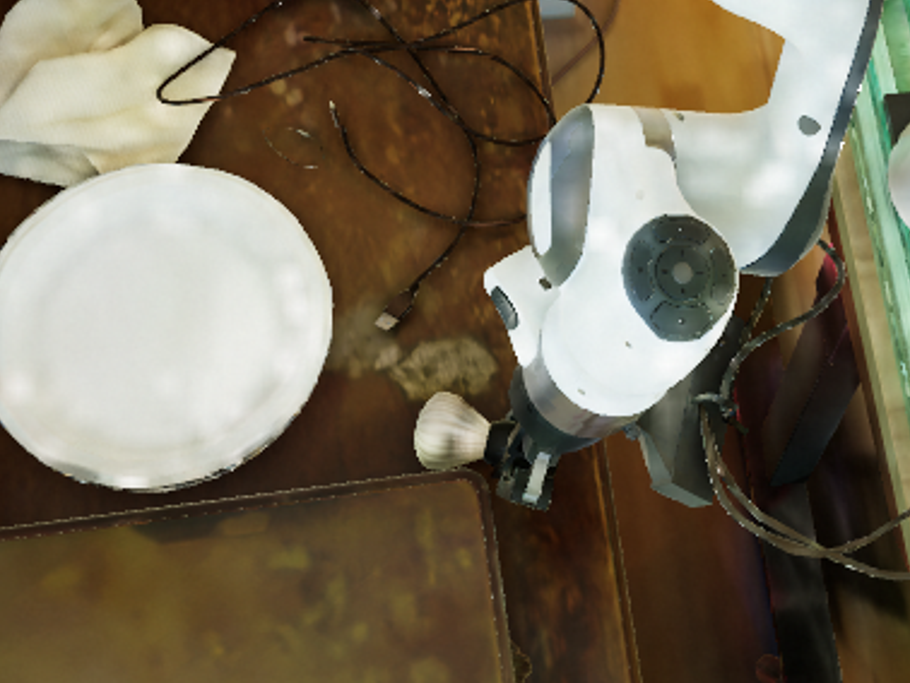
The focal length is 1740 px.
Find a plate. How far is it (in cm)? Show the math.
Position in the image: (208, 299)
Edge pixels: (18, 439), (290, 212)
Size in the image = √((290 − 18)² + (439 − 212)²) = 354 px
Physical size ≈ 25.7 cm
Distance from the camera = focal length × physical size ÷ size in the image = 1740 × 25.7 ÷ 354 = 126.3 cm
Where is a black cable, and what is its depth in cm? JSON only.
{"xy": [396, 309], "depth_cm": 134.2}
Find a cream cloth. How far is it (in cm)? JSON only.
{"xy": [75, 63], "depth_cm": 136.0}
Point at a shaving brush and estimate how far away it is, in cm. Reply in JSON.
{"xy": [436, 434], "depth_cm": 123.5}
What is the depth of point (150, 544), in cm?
114.7
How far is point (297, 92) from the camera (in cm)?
141.9
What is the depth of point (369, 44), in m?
1.428
